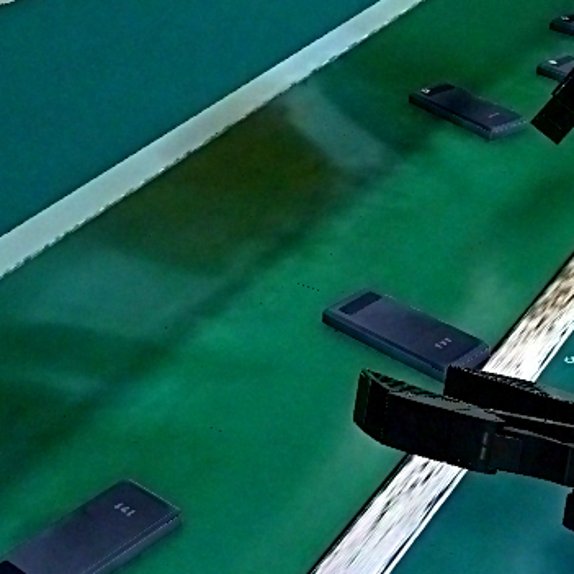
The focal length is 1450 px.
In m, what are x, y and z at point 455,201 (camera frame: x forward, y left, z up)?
(1.170, -0.137, 0.069)

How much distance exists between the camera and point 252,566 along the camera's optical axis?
0.801 meters

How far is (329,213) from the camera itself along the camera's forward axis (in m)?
1.155

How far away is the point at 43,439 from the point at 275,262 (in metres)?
0.256

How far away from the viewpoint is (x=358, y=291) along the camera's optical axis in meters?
1.026

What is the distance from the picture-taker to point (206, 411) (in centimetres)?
92.5

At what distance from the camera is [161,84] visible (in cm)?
138.5

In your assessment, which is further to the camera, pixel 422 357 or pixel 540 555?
pixel 422 357

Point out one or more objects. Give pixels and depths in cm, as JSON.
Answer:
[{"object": "dark rectangular slab", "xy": [453, 103], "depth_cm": 131.4}]

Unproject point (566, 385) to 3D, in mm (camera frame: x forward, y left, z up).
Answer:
(940, -181, -63)

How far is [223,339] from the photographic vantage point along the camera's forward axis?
0.997m

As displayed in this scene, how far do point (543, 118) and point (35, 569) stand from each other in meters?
0.517

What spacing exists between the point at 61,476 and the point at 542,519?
28.0 centimetres

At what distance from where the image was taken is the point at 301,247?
110.7cm

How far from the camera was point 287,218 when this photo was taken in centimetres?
114.9

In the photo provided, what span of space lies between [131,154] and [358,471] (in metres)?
0.474
